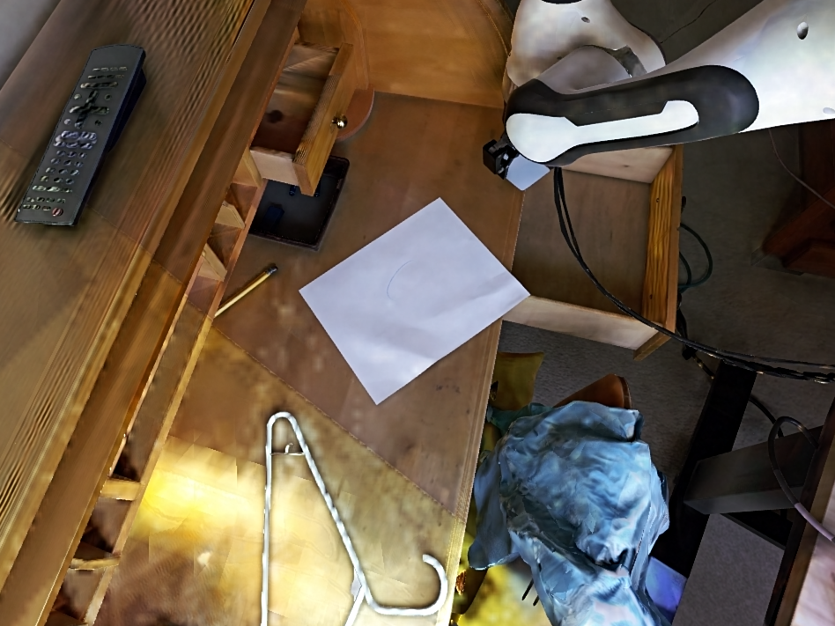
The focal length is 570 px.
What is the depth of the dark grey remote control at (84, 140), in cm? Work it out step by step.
True size ≈ 19.2 cm
Edges: (45, 224), (129, 44)
Apparent size = √((129 − 45)² + (224 − 44)²) = 199 px
Distance = focal length × true size ÷ apparent size = 570 × 19.2 ÷ 199 = 55.0 cm
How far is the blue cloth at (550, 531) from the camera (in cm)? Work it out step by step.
True size ≈ 26.9 cm
Edges: (476, 534), (668, 528)
Apparent size = √((668 − 476)² + (534 − 528)²) = 192 px
Distance = focal length × true size ÷ apparent size = 570 × 26.9 ÷ 192 = 79.9 cm
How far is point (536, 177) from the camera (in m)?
0.897
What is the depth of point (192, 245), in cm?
54.5
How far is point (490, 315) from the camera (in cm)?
83.9
